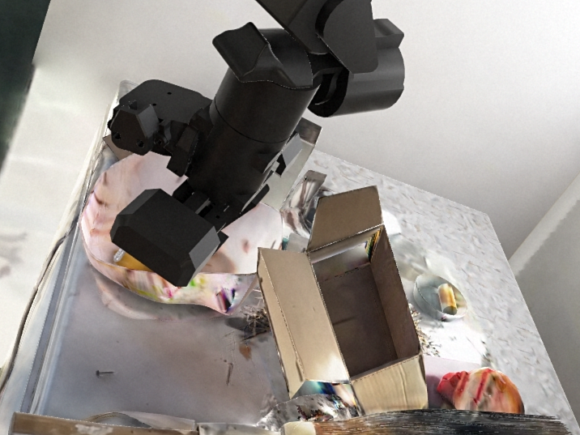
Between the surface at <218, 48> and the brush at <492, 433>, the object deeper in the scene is the brush at <492, 433>.
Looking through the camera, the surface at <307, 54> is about 0.51 m away.
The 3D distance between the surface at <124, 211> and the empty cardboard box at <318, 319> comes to 0.25 m.
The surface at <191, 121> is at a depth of 0.53 m.
